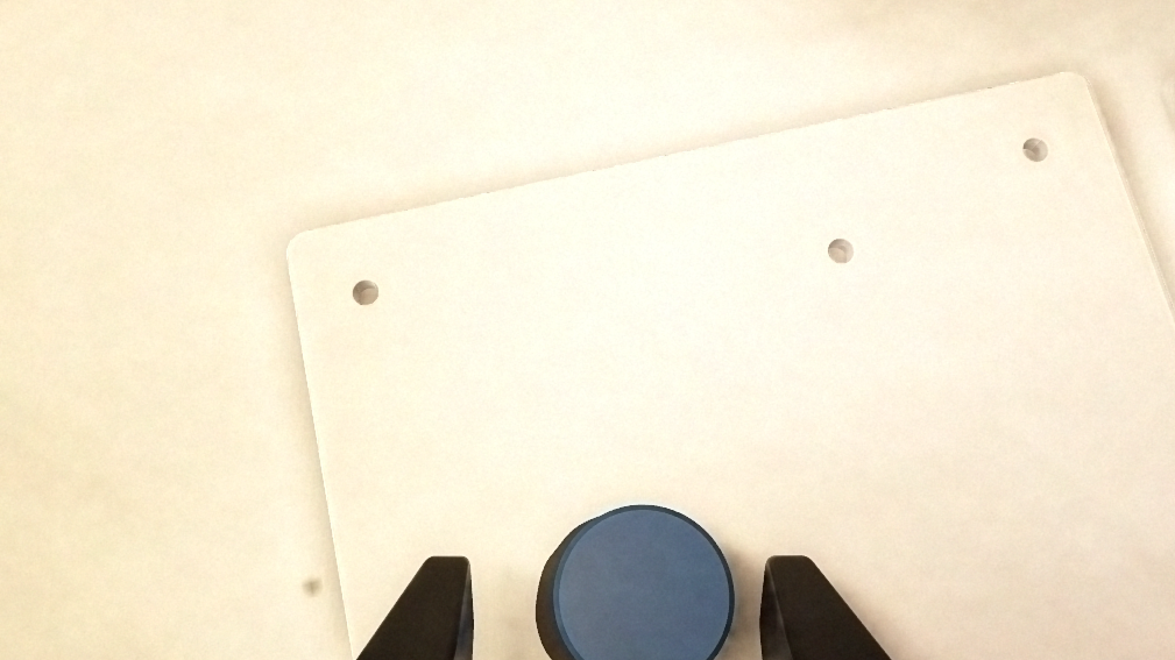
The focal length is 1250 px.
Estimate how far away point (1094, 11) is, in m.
0.181
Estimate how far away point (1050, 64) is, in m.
0.179
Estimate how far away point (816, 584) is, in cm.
11.5
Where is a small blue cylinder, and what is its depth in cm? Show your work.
Location: (672, 608)
Endpoints: (562, 638), (725, 557)
Apparent size = √((725 - 562)² + (638 - 557)²) = 182 px
Actual size ≈ 1.6 cm
Distance from the camera = focal length × actual size / apparent size = 1250 × 1.6 / 182 = 11.0 cm
